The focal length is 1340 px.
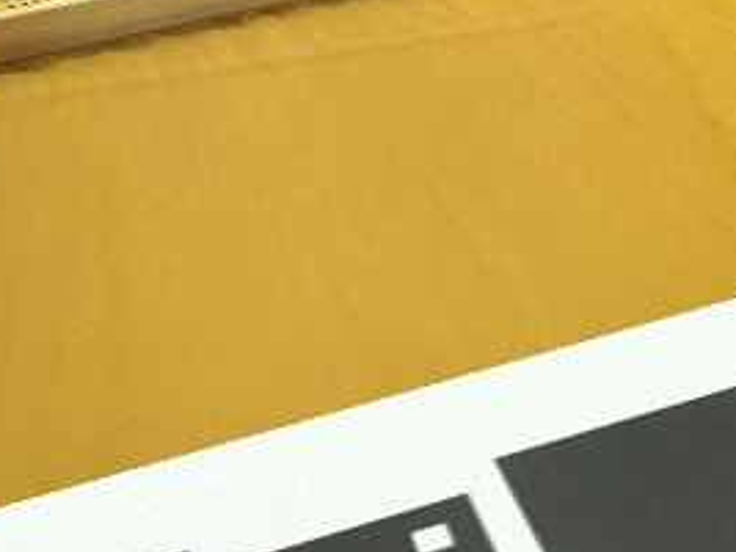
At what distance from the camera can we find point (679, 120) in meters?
0.19

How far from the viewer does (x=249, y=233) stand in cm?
18.4

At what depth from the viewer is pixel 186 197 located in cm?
20.1

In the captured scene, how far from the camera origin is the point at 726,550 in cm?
7.8

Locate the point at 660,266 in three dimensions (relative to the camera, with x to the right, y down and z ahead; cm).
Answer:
(3.4, -0.1, 15.3)

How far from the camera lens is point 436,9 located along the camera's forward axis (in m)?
0.27

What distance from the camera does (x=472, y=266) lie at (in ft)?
0.53

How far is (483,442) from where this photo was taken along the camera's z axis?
0.298 feet

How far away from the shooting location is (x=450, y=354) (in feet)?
0.47

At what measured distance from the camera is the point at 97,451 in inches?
5.55
